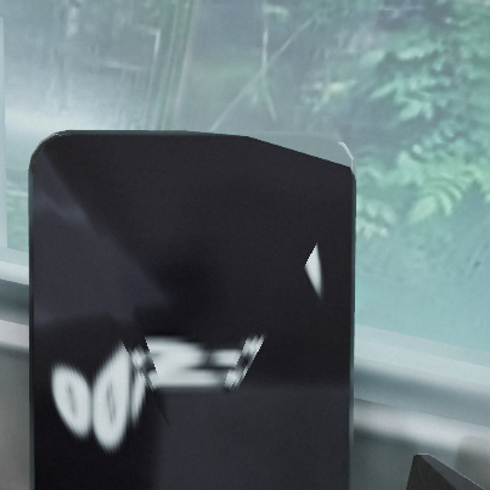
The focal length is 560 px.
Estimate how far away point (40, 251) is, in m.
0.121
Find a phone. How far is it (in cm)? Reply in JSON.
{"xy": [241, 367], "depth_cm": 12.3}
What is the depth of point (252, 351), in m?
0.123
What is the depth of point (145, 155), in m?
0.121
